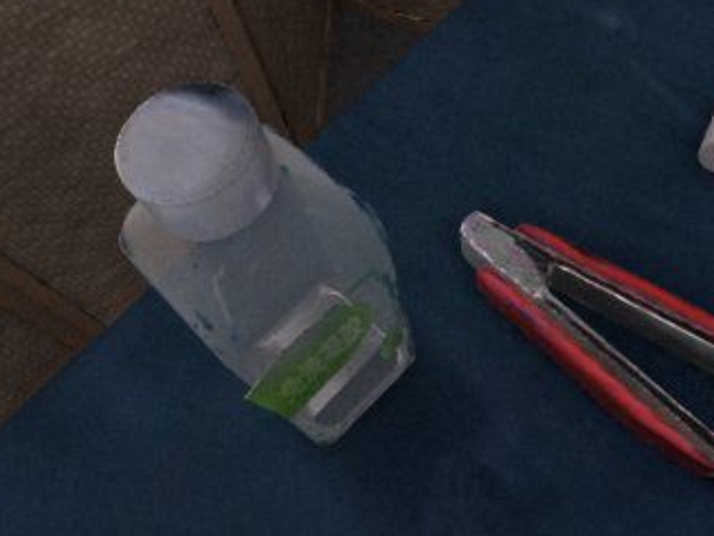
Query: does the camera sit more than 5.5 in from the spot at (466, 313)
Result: Yep.
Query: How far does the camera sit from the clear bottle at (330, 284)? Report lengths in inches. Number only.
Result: 6.4
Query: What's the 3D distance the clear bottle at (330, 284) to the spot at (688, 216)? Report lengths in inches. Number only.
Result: 7.1
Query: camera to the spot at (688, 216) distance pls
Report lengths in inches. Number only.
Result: 10.5
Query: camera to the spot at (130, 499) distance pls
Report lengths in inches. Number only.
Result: 10.1
